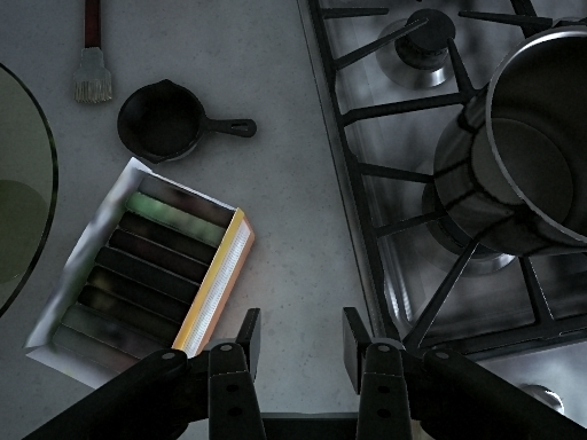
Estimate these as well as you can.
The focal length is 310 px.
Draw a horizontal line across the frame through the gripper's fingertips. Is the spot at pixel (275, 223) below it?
No.
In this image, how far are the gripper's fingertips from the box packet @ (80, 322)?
About 152 mm.
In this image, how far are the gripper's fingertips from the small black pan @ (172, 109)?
About 317 mm.
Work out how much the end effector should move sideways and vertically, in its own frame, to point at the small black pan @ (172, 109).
Left: 146 mm; up: 157 mm.
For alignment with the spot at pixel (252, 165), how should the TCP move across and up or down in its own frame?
Left: 51 mm; up: 91 mm.
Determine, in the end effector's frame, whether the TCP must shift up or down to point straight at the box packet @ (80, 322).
Down.
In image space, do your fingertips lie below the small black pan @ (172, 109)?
Yes.
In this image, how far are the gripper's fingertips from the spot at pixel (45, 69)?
About 443 mm.
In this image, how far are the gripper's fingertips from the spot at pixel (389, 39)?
About 342 mm.
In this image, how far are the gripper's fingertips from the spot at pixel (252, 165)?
About 241 mm.
